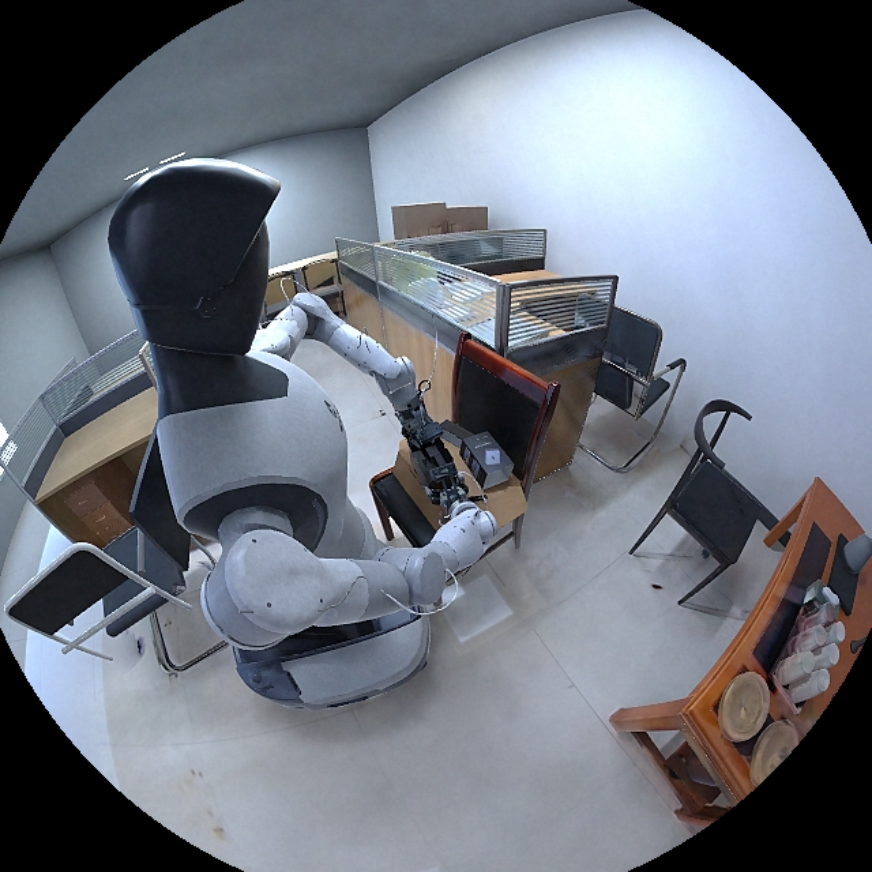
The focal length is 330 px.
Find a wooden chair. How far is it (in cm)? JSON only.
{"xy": [499, 382], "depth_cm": 101.3}
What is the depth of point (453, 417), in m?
1.30
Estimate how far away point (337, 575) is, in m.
0.36
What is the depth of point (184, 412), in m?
0.30
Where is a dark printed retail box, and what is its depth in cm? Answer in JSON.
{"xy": [484, 470], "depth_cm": 100.7}
